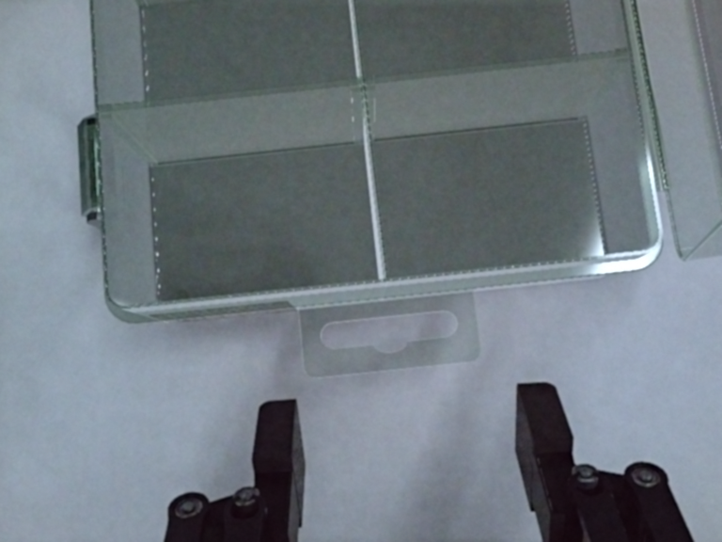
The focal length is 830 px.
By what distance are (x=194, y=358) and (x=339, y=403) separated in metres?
0.042

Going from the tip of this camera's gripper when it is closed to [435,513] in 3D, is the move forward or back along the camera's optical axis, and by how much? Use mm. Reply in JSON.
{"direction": "forward", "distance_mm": 49}

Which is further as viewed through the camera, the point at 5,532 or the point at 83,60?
the point at 83,60

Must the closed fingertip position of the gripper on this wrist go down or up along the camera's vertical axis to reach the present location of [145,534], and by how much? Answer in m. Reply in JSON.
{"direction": "down", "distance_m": 0.036}

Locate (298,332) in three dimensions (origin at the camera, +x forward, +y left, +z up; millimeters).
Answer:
(230, 17, -17)

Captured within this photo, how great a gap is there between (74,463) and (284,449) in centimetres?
9.4

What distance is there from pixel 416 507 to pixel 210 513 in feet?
0.285

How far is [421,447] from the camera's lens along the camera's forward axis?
0.224 m

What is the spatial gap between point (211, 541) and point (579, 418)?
0.114 m

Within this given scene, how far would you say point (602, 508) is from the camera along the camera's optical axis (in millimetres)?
140

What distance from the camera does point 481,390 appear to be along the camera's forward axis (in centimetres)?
22.6

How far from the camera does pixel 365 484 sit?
0.730 feet

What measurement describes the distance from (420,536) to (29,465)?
0.108 meters

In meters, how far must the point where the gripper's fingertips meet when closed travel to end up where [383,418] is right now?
0.054

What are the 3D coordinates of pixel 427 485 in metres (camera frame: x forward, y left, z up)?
(0.222, -0.018, -0.057)

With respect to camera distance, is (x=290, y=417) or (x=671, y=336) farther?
(x=671, y=336)

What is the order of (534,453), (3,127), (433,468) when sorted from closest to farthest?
(534,453), (433,468), (3,127)

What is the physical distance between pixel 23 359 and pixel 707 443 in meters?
0.187

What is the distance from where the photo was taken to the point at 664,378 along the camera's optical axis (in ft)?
0.737

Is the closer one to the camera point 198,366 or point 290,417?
point 290,417

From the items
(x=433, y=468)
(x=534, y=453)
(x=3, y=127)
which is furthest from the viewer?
(x=3, y=127)

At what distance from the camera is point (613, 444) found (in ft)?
0.729

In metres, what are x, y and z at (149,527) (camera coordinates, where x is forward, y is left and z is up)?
(0.222, 0.057, -0.069)

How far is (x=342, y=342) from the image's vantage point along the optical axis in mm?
229

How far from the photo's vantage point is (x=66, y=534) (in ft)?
0.730

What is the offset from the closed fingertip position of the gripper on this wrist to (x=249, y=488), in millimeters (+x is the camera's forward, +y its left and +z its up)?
(-22, 30, -5)

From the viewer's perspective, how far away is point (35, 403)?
229mm
